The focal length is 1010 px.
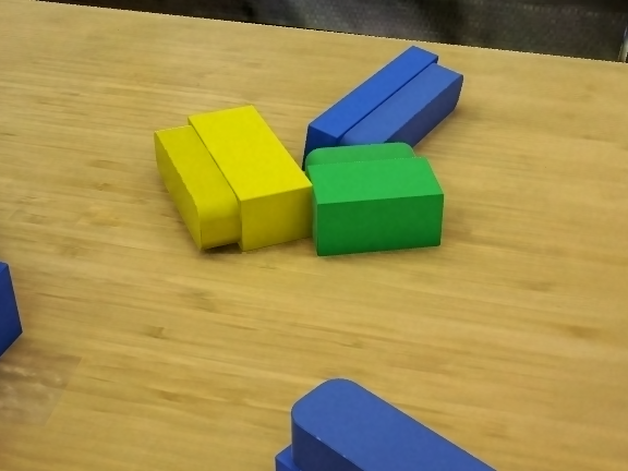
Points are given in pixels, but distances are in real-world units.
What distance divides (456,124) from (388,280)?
17.0cm

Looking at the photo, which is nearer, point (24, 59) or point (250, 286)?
point (250, 286)

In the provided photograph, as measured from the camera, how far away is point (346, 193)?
497 mm

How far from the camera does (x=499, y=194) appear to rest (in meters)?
0.556

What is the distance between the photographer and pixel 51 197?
1.821 ft

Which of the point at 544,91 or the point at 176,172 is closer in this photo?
the point at 176,172

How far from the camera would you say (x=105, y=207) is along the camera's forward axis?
0.547 m

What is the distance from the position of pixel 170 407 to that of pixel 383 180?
0.532ft

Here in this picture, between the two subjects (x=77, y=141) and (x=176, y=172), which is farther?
(x=77, y=141)

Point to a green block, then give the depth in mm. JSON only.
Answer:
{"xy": [402, 194], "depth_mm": 495}

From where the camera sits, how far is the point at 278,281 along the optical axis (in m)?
0.490

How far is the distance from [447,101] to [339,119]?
0.309ft

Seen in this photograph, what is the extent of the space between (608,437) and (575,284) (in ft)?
0.340

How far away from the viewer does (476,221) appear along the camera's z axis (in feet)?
1.749

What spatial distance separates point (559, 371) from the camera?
0.434m

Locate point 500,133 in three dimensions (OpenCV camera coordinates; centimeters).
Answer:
(11.5, -6.2, 61.5)

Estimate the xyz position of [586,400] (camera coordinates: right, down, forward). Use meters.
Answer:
(0.114, 0.069, 0.419)

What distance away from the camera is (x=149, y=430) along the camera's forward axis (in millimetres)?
408
